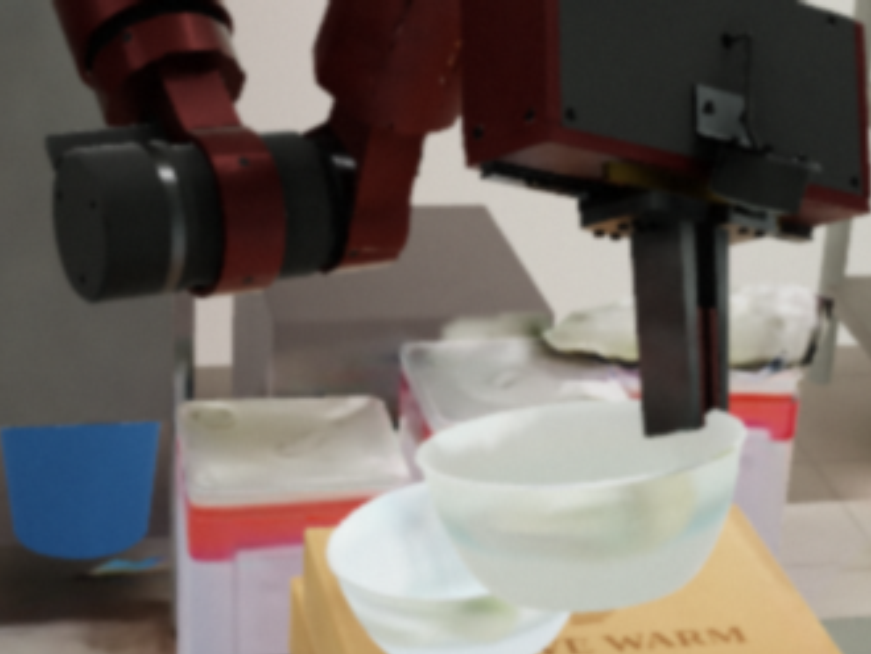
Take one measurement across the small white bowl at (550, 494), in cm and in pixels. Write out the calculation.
Real size ≈ 9.4 cm
Edges: (436, 506), (731, 506)
Size in pixels = 731 - 436 = 295 px
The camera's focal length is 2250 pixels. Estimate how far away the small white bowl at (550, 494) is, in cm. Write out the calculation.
Distance = focal length × real size / size in pixels = 2250 × 9.4 / 295 = 71.7 cm
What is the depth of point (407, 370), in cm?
265.5
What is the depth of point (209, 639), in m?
2.37
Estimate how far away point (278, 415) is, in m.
2.50
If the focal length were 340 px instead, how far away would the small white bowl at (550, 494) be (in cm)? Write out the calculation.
Distance = focal length × real size / size in pixels = 340 × 9.4 / 295 = 10.8 cm
